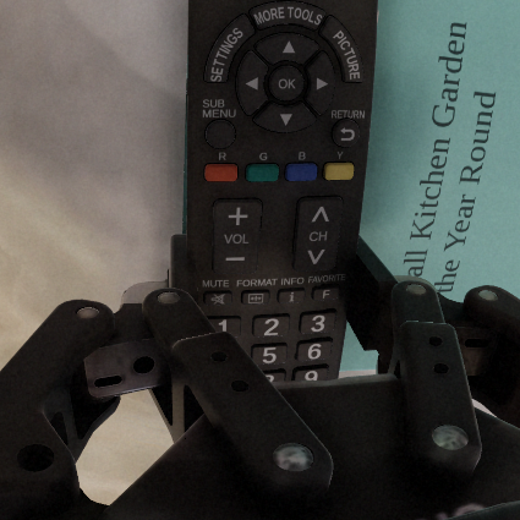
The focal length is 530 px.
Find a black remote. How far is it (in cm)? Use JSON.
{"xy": [247, 59], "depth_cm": 12.8}
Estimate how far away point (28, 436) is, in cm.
7.6
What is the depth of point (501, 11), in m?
0.15
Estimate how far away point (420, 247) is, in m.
0.18
